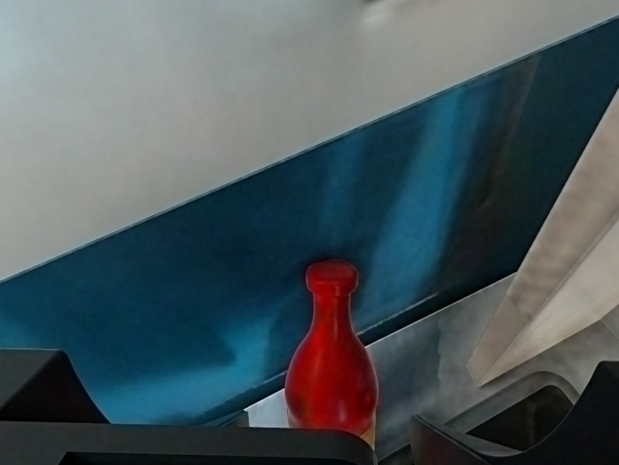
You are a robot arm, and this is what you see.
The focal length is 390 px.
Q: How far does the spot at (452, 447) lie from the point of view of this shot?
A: 10.3 cm
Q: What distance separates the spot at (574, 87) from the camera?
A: 11.9 cm
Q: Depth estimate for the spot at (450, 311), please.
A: 20.9 cm
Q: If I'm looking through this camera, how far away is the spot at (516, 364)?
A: 18.7 cm
